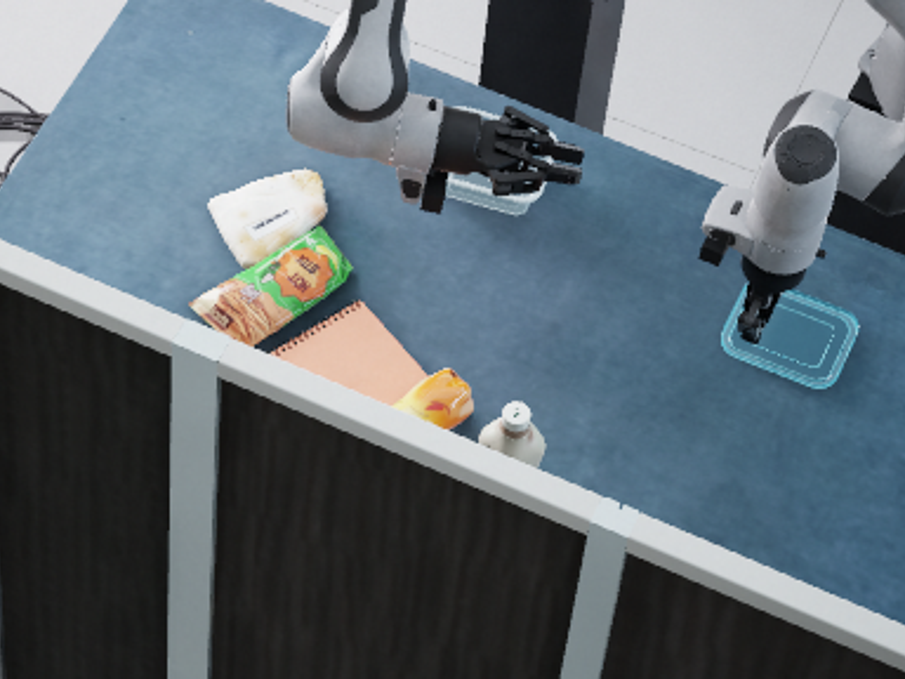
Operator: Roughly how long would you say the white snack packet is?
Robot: 0.14 metres.
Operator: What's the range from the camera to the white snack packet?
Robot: 4.52 metres.
